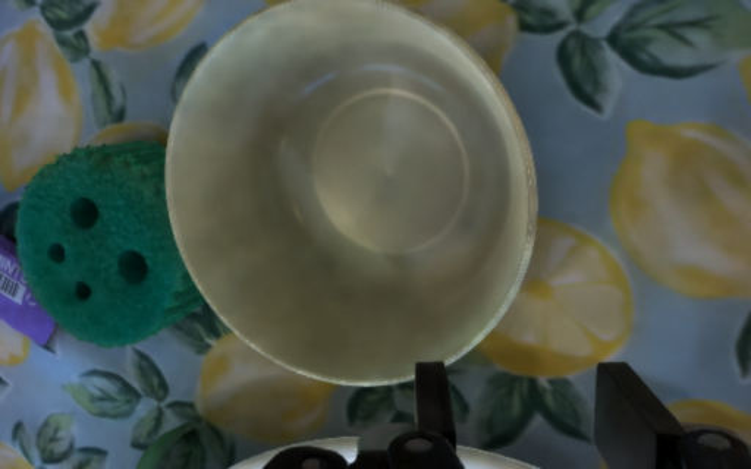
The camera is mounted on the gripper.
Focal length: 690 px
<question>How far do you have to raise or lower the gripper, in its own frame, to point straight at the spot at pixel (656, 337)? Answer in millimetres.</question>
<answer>Down by 29 mm.</answer>
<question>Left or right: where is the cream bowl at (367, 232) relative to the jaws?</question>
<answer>Left.</answer>
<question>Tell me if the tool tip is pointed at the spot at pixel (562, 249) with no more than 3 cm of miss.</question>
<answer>No.</answer>
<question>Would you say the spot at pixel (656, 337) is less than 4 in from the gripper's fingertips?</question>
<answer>No.</answer>
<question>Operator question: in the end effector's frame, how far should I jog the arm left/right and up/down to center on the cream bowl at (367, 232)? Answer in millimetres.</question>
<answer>Left by 41 mm and up by 10 mm.</answer>
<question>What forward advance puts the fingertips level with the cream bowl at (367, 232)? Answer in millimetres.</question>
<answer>About 151 mm.</answer>
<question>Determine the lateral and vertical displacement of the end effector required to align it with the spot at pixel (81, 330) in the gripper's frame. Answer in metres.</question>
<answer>Left by 0.183 m and down by 0.042 m.</answer>
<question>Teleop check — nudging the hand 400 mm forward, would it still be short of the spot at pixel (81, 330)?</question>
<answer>No.</answer>
